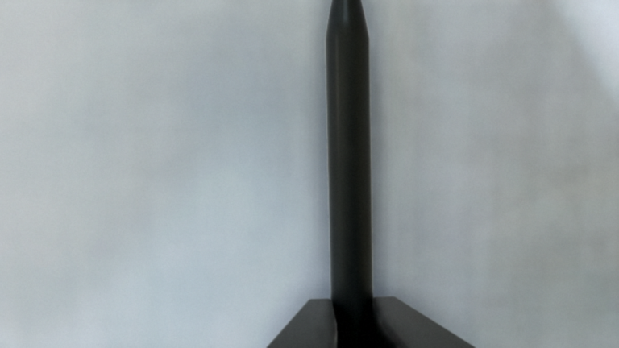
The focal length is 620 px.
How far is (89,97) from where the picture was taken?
0.12m

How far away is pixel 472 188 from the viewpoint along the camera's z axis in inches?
4.80

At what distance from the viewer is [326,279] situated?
12.3cm

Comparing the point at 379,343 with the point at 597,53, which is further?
the point at 597,53

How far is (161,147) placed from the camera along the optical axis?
12.0 cm

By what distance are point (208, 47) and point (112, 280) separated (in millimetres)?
50

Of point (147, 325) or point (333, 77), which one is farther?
point (147, 325)

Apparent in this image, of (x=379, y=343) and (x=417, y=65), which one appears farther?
(x=417, y=65)

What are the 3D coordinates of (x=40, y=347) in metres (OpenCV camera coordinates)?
(-0.054, 0.035, 0.124)

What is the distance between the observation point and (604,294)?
0.408 feet

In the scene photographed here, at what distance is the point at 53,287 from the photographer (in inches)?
4.84

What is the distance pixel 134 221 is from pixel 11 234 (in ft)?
0.08

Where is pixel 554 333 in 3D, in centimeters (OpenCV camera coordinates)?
(5.0, 3.2, 12.5)

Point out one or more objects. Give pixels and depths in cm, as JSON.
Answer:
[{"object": "dark grey pen", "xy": [351, 171], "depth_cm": 10.0}]

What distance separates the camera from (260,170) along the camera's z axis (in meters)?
0.12

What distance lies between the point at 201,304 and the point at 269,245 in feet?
0.06

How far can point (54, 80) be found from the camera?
0.12 metres

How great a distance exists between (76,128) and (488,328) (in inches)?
3.57
